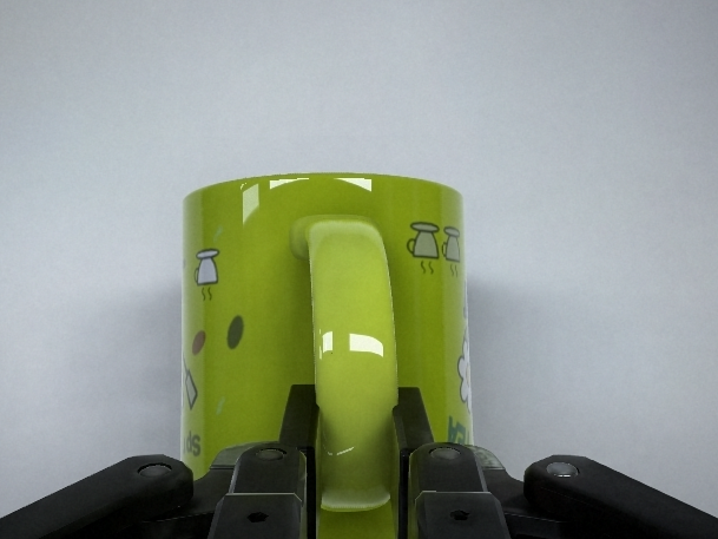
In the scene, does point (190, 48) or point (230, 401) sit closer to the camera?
point (230, 401)

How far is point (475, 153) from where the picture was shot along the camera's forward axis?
343mm

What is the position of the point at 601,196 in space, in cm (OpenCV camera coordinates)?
(9.8, -2.9, 33.8)

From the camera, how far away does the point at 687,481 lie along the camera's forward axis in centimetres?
31.0

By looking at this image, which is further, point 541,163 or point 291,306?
point 541,163

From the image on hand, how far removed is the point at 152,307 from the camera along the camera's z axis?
0.33 metres

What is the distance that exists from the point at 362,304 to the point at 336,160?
17.5cm

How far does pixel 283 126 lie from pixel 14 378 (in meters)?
0.14

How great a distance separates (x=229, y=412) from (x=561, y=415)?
152 mm

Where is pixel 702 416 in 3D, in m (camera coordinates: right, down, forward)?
(0.129, 0.055, 0.316)

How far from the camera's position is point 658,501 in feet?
0.41

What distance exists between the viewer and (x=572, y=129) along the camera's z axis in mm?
346

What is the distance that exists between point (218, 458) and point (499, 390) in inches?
7.24

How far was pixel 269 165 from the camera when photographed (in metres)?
0.34

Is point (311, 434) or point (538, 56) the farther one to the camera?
point (538, 56)

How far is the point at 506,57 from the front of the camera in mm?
354

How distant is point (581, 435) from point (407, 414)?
0.549 ft

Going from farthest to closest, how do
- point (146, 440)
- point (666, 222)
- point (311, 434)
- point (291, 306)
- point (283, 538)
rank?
point (666, 222), point (146, 440), point (291, 306), point (311, 434), point (283, 538)

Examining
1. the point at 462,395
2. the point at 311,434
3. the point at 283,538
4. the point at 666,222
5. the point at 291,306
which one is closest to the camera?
the point at 283,538

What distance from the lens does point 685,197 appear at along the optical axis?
33.8cm

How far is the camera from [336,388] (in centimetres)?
17.0

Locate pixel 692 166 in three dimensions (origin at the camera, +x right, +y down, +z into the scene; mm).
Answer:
(135, -42, 341)

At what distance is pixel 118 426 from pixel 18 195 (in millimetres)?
103
